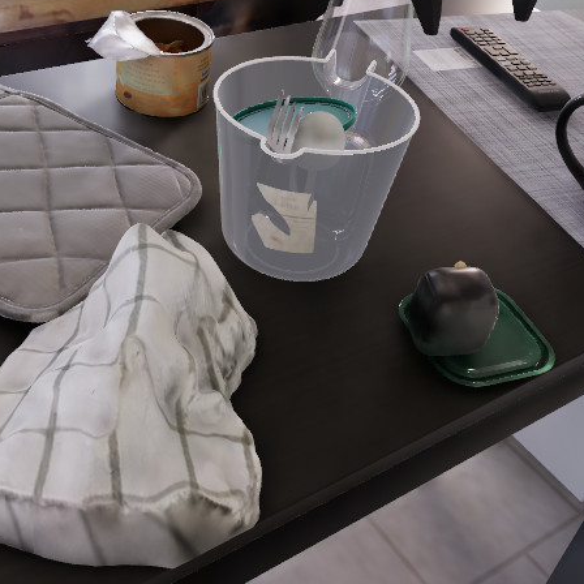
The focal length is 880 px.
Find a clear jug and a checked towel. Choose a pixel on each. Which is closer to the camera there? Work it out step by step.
Clear jug: at (314, 217), depth ≈ 57.1 cm
Checked towel: at (69, 437), depth ≈ 44.1 cm
Comparison: 44.1 < 57.1
Closer to the camera: checked towel
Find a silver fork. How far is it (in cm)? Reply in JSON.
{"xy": [271, 138], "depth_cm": 53.6}
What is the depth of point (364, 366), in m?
0.570
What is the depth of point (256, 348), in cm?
57.0
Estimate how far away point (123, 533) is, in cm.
43.5
